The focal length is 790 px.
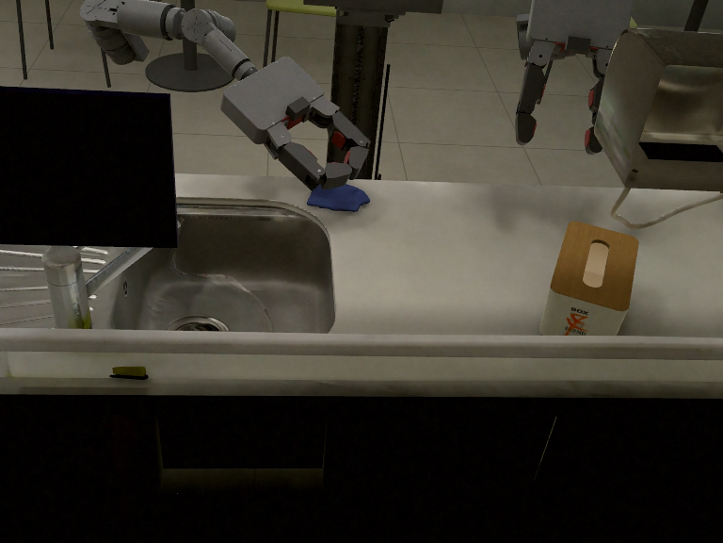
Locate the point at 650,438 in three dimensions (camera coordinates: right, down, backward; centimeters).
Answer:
(47.3, 27.3, -128.3)

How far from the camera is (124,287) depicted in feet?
4.51

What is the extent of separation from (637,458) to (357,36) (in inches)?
52.68

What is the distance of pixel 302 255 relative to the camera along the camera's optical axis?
158.8 centimetres

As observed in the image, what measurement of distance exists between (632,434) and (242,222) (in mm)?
809

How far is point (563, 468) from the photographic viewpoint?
1.31m

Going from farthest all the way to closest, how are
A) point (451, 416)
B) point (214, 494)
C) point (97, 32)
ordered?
point (214, 494), point (97, 32), point (451, 416)

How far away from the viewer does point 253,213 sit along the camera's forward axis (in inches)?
60.80

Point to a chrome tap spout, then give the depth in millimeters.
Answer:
(120, 263), 1172 millimeters

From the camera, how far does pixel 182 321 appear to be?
1499 millimetres

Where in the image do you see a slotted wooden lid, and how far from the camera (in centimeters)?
[578,254], 132.3 centimeters

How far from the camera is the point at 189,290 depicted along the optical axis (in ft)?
5.15

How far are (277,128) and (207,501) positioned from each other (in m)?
1.08

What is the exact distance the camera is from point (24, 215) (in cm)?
92.8

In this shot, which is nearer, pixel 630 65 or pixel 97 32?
pixel 630 65

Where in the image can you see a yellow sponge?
[122,372]

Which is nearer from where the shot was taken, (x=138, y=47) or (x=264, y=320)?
(x=264, y=320)

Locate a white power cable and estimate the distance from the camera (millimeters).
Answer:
(625,222), 1124 millimeters

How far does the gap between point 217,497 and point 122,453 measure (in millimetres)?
586

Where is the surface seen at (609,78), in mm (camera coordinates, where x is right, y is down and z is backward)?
(320, -248, -1014)

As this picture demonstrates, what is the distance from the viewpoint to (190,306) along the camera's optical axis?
5.026ft
